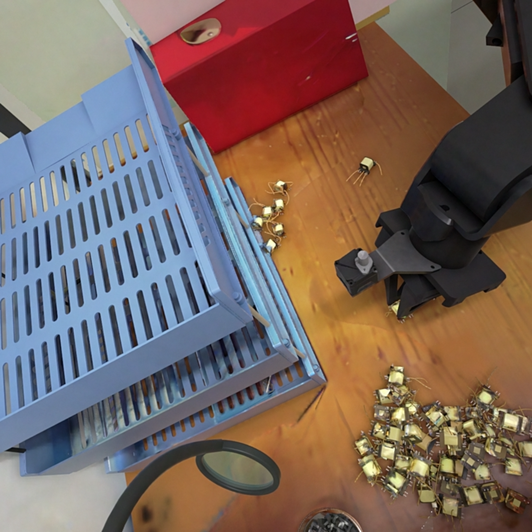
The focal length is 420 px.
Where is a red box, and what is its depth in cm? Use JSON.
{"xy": [307, 58], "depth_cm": 60.9}
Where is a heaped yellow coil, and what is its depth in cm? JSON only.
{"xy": [416, 434], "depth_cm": 40.6}
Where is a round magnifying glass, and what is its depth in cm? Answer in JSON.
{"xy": [230, 459], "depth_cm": 27.3}
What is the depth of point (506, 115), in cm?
28.0
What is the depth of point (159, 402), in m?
0.54
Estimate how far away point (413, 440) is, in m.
0.41
